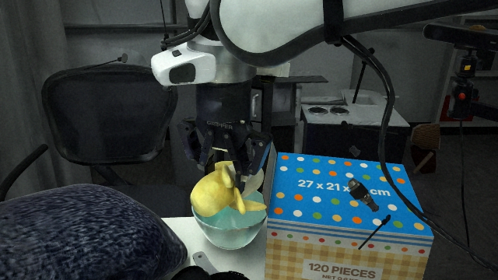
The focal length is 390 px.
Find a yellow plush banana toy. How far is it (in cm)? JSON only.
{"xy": [225, 193], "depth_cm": 55.9}
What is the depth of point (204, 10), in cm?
42.3
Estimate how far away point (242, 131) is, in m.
0.519
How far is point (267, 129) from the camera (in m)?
2.303
